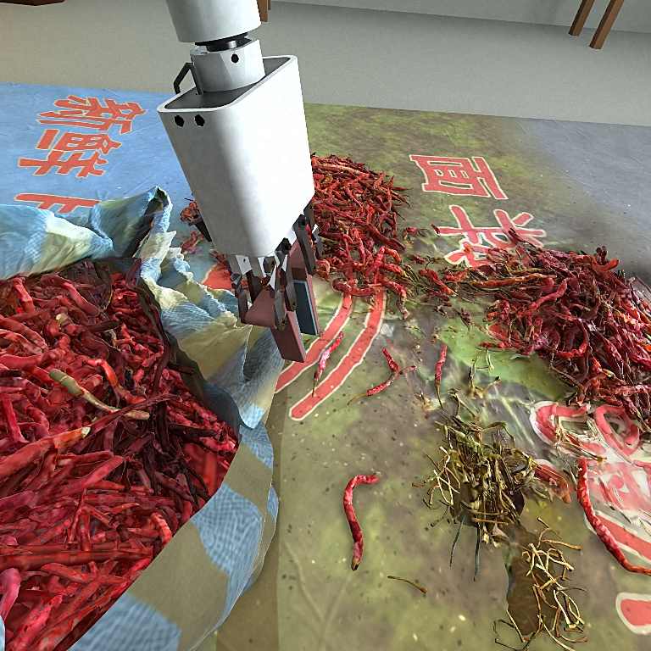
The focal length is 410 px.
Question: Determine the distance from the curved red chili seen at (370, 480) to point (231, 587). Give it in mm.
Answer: 181mm

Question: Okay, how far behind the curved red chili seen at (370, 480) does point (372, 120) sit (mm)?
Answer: 652mm

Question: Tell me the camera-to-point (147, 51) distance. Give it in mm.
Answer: 1348mm

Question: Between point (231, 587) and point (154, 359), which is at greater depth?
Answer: Point (154, 359)

